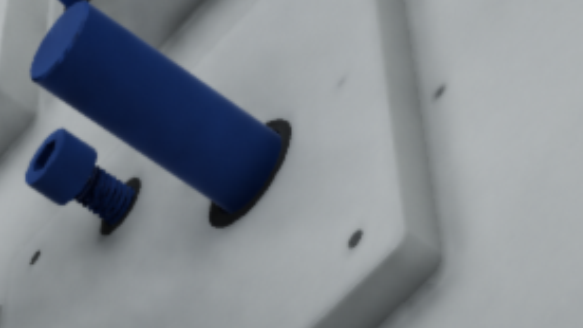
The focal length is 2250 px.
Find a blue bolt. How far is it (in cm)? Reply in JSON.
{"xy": [70, 176], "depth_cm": 42.0}
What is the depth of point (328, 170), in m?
0.362
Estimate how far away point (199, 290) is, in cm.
37.8
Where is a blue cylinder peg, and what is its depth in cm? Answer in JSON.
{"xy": [210, 140], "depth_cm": 37.6}
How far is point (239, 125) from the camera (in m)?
0.379
